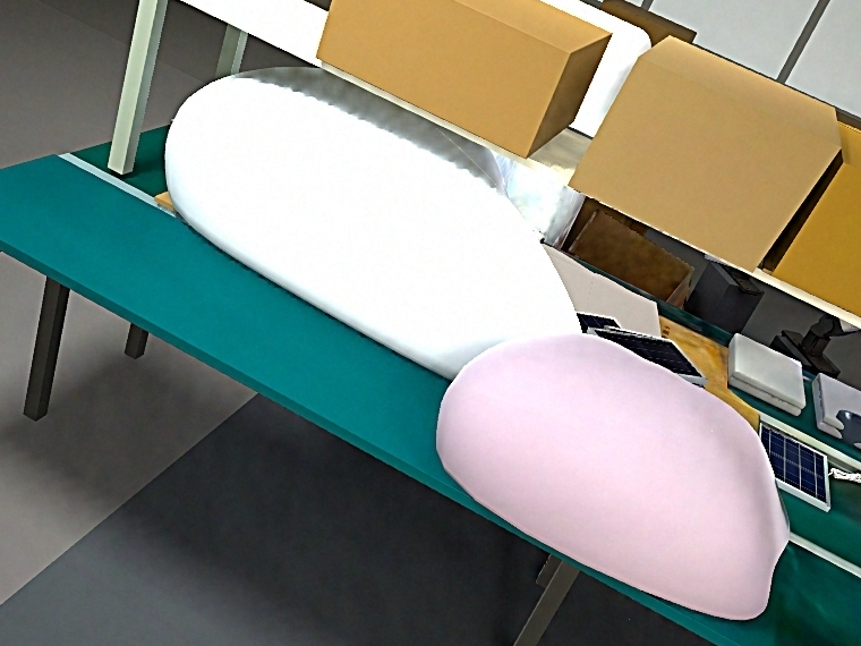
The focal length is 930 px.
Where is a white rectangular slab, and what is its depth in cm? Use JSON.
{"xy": [782, 383], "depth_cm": 226.8}
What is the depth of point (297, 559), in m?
2.307
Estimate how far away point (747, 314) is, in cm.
296.7
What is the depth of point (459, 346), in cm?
177.0
